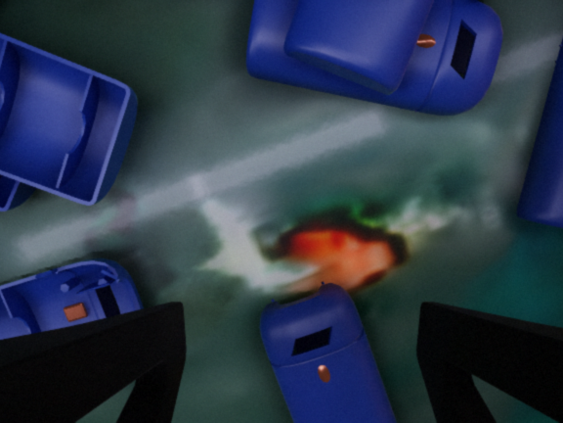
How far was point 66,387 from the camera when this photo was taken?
0.148 feet

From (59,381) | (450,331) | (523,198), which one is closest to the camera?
(59,381)

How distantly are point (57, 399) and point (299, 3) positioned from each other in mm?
128

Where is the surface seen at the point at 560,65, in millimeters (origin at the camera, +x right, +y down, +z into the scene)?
(108, -56, 150)

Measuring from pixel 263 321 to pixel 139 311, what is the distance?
9.6 centimetres

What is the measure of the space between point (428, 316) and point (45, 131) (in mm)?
141

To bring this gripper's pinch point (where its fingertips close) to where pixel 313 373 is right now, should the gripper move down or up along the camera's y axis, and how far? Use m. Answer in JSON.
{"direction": "down", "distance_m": 0.038}

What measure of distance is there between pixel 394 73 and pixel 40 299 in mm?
167

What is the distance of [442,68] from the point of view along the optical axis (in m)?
0.14

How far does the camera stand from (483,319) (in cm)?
6.3

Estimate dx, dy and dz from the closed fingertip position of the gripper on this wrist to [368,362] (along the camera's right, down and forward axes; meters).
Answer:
(0.031, 0.035, 0.069)

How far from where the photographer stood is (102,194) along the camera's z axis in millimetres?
137

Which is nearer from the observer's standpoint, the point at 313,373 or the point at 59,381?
the point at 59,381

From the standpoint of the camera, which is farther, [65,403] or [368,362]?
[368,362]

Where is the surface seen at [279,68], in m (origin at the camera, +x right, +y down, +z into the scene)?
(-0.001, -0.053, 0.144)

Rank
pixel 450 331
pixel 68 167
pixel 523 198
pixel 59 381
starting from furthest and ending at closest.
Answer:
pixel 523 198 > pixel 68 167 > pixel 450 331 > pixel 59 381

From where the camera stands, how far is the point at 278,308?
160 mm

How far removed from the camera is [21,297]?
0.544 feet

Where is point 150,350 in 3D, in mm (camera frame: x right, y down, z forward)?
(-23, 24, 69)

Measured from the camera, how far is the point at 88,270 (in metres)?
0.16

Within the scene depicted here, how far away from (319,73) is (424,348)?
0.10 m

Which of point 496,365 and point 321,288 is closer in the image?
point 496,365

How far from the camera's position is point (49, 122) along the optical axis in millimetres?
143

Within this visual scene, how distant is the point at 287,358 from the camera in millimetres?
158

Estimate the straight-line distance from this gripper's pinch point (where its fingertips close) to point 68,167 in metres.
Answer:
0.10

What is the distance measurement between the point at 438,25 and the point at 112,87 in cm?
11.5

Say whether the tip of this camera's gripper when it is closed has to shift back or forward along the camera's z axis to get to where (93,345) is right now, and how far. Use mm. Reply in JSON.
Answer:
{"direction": "back", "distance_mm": 41}
